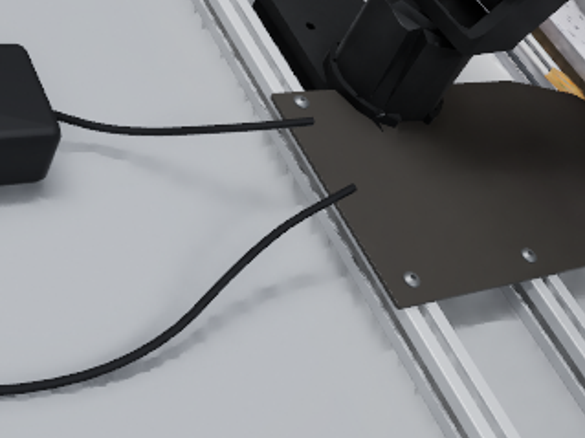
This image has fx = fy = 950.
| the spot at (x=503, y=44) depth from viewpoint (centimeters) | 47.2 |
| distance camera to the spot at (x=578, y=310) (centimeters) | 47.8 |
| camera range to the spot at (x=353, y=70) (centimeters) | 49.9 |
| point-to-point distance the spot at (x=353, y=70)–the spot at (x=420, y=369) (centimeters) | 16.4 |
